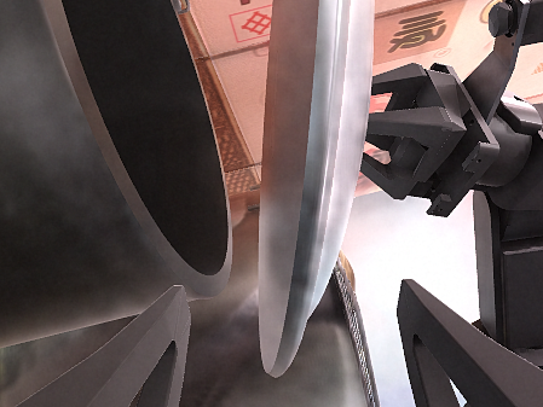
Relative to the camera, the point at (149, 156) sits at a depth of 18 inches.
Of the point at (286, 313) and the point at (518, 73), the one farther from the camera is the point at (518, 73).
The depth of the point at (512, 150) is 10 inches.
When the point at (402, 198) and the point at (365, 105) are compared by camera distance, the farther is the point at (402, 198).
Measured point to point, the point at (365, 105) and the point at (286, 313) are 3 inches apart.
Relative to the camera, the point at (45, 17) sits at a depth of 6 inches.
